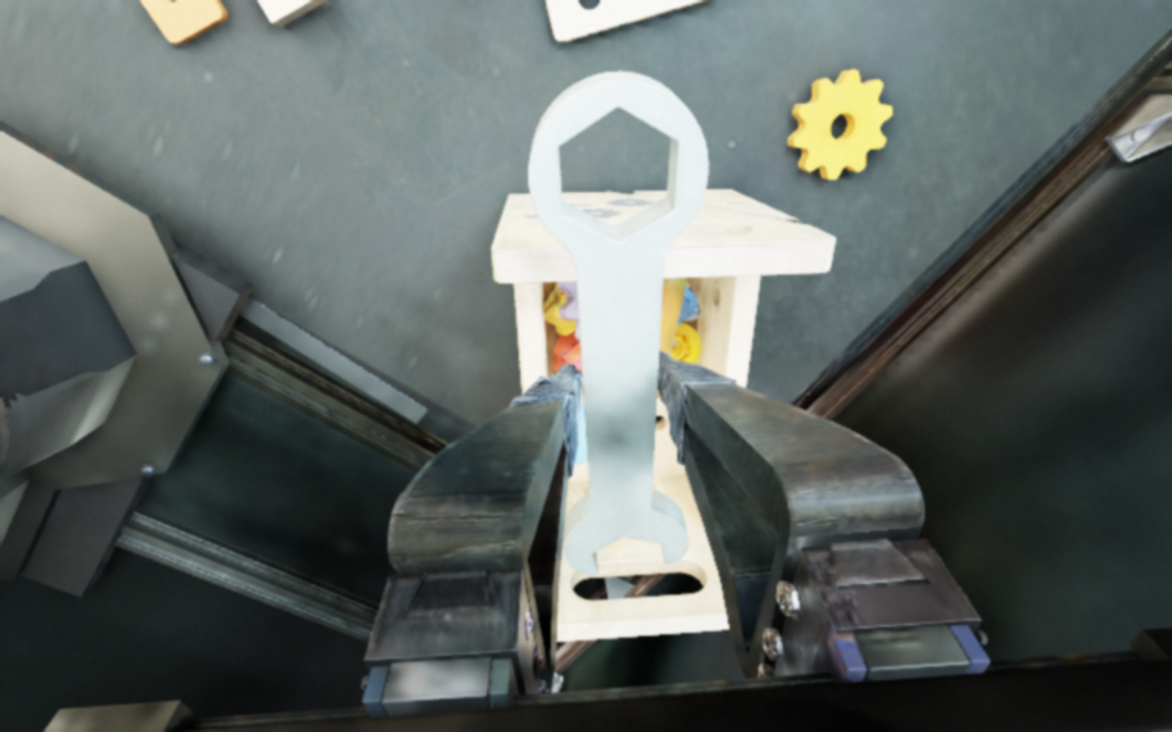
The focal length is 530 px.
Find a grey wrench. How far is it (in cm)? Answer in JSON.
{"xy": [621, 455], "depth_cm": 15.9}
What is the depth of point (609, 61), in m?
0.276
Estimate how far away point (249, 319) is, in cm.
32.1
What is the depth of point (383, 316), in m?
0.327
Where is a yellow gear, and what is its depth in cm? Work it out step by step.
Location: (837, 95)
Opposite edges: (792, 113), (881, 133)
Apparent size = √((881 - 792)² + (133 - 113)²) = 91 px
Physical size ≈ 5.1 cm
Depth = focal length × physical size / apparent size = 530 × 5.1 / 91 = 29.7 cm
